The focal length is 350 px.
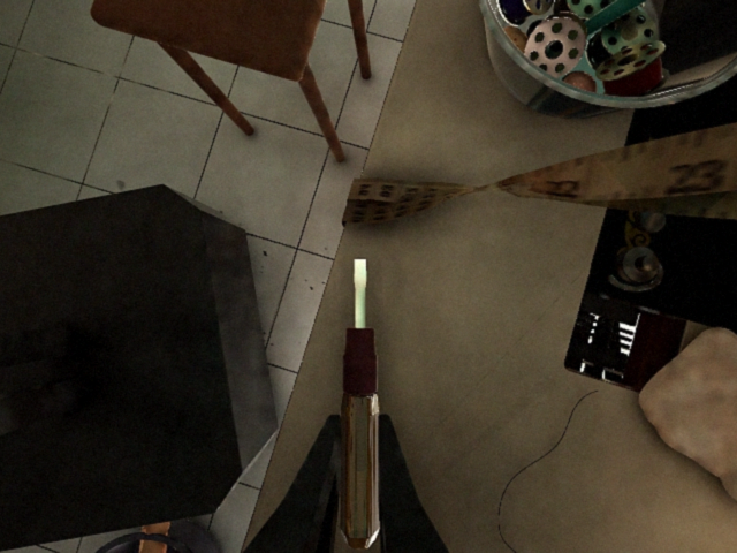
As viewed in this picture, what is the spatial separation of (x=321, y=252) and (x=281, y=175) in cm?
22.8

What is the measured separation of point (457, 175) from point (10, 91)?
1.370 meters

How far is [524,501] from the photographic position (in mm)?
139

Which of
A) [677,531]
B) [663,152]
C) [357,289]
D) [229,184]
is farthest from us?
[229,184]

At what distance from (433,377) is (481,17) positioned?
15.5 centimetres

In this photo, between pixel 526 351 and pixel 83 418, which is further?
pixel 83 418

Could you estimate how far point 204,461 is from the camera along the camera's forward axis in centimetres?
63.8

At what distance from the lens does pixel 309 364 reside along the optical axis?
0.481ft

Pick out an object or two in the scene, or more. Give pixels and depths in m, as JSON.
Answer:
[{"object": "bobbin", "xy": [540, 52], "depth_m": 0.133}, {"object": "amber handled screwdriver", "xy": [357, 424], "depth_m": 0.105}, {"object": "teal handled seam ripper", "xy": [605, 15], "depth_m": 0.128}, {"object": "stool", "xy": [289, 43], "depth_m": 0.463}]

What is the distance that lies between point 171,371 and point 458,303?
66.1cm

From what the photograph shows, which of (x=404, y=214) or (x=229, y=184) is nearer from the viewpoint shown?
(x=404, y=214)

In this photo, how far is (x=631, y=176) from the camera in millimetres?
72

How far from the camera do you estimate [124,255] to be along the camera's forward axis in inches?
26.17

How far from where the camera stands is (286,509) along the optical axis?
0.071m

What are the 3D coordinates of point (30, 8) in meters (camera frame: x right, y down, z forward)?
(-0.915, -0.726, 0.983)

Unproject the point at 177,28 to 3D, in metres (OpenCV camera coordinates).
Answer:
(-0.251, -0.327, 0.472)

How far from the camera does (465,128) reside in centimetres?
14.8

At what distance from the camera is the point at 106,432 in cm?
65.0
